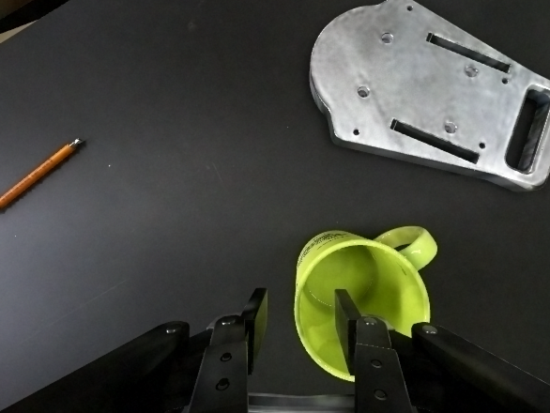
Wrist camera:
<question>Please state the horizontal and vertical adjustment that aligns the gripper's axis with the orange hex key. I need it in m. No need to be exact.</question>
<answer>Left by 0.26 meters and up by 0.12 meters.</answer>
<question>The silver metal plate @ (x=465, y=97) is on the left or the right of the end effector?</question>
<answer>Right.</answer>
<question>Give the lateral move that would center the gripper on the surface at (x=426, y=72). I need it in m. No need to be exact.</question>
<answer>Right by 0.14 meters.</answer>
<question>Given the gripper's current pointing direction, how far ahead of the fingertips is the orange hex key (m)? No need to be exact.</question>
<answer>0.10 meters.</answer>
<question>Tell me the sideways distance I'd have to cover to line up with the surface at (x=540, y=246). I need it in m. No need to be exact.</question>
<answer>Right by 0.26 meters.</answer>
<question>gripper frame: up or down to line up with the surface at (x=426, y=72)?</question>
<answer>Up.</answer>
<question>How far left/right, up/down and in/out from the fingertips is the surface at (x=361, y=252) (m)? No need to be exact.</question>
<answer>Right by 0.06 meters, up by 0.01 meters and forward by 0.10 meters.</answer>
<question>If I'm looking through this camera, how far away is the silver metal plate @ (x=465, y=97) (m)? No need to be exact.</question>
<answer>0.23 meters.</answer>
